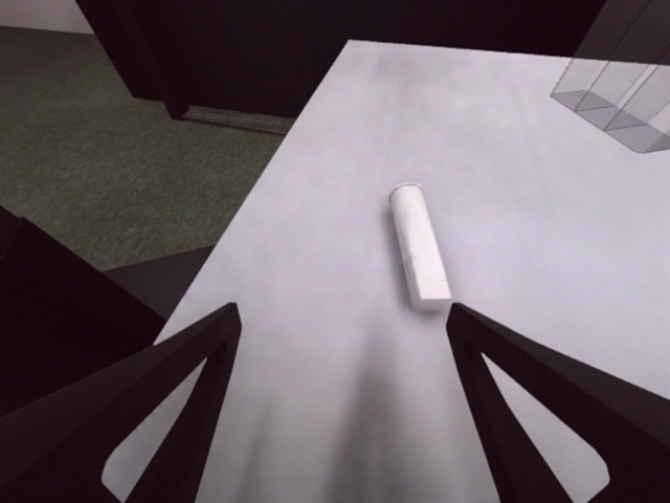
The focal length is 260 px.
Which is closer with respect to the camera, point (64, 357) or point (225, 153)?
point (64, 357)

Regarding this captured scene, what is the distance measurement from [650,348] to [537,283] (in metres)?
0.06

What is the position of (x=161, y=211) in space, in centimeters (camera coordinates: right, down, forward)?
(-70.1, -16.3, 106.5)

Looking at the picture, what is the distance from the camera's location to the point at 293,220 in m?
0.20

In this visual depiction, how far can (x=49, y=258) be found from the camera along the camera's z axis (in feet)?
0.83

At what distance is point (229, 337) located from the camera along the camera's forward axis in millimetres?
96

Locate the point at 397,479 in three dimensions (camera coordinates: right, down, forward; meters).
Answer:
(0.027, 0.098, 0.113)

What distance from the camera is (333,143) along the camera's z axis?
0.26 metres

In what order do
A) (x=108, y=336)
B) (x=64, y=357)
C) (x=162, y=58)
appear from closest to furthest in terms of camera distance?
(x=64, y=357), (x=108, y=336), (x=162, y=58)

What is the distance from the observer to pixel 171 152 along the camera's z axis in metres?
1.30

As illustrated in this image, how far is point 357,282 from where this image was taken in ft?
0.56

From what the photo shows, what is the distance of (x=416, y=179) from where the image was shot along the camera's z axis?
0.749 feet

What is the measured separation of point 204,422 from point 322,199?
0.17 metres

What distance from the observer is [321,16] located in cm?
102.9

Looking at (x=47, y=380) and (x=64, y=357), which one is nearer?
(x=47, y=380)

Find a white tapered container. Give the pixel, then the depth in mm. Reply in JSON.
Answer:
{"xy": [404, 205], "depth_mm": 179}

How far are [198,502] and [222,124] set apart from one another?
5.319ft

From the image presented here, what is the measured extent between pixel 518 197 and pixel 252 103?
1513 mm
